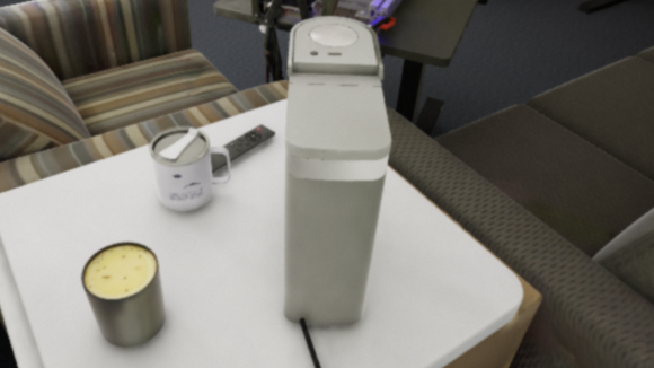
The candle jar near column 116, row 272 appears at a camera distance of 67.1 centimeters.
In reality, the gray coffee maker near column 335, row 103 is 10.5 centimeters wide.
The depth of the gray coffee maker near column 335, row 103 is 61.6 centimeters.
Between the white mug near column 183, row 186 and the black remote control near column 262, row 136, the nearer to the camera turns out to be the white mug.
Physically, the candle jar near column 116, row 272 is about 12.8 centimeters in length.
